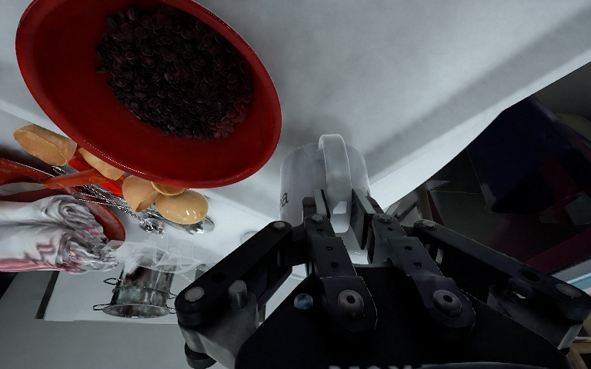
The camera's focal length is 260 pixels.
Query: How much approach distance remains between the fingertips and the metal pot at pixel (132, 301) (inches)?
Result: 7.2 in
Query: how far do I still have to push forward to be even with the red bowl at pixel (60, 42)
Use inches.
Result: 1.4 in
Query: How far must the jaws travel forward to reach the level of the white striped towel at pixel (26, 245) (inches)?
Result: 4.4 in
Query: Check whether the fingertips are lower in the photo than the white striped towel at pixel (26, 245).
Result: No
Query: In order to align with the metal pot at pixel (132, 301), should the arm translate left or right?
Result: Left
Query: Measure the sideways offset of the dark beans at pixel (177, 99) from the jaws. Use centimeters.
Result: Left 12.3 cm
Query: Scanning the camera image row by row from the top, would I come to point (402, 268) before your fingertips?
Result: No
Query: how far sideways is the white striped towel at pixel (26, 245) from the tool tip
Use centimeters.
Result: Left 34.4 cm
